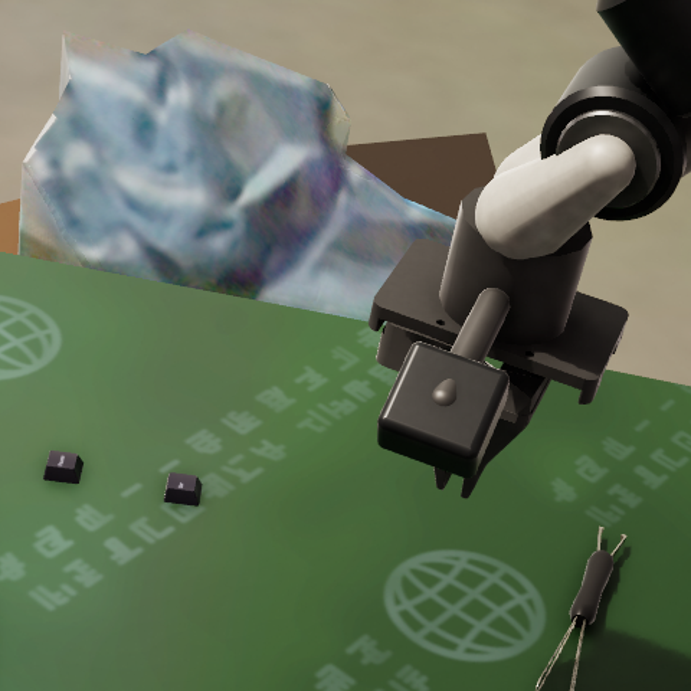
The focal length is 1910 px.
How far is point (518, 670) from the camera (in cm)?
94.6
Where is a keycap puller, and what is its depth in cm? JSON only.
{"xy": [592, 583], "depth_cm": 98.8}
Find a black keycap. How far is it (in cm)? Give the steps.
Location: (189, 493)
Edges: (165, 486), (201, 491)
Apparent size = sqrt((201 - 165)^2 + (491 - 486)^2) = 36 px
Real size ≈ 1.9 cm
Depth = focal length * real size / apparent size = 1910 * 1.9 / 36 = 100.8 cm
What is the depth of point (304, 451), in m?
1.048
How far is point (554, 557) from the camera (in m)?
1.016
